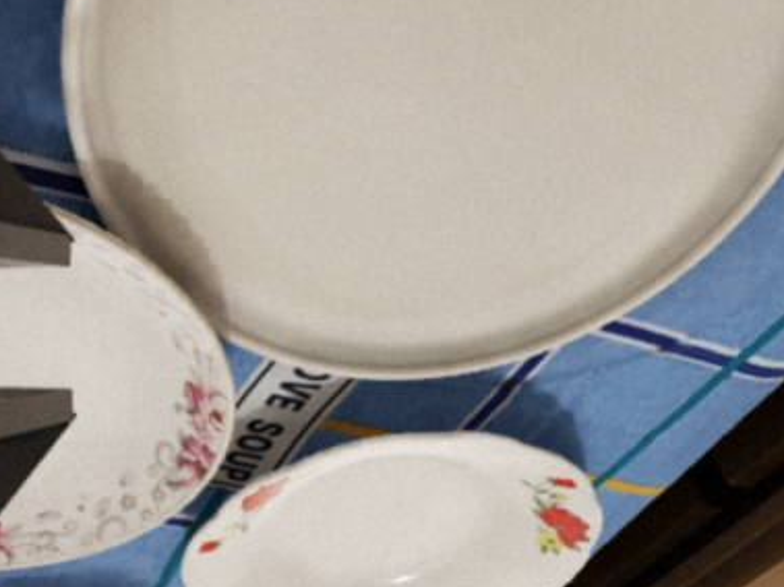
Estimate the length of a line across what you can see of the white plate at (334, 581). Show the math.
True size ≈ 17.8 cm
Opposite edges: (182, 580), (601, 511)
Size in pixels = sqrt((601 - 182)^2 + (580 - 511)^2) = 425 px
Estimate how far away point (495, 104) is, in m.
0.232
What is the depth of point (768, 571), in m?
0.379
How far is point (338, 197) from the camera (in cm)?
24.8
